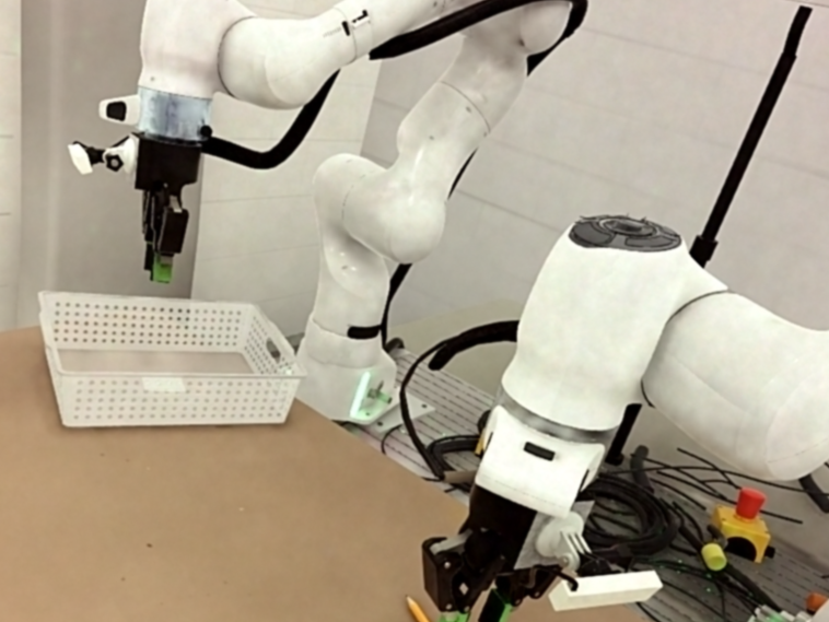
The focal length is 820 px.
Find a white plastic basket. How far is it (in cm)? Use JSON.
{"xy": [172, 380], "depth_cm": 92.4}
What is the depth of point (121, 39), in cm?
203.6
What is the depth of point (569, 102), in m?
2.621
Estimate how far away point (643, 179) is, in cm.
252.9
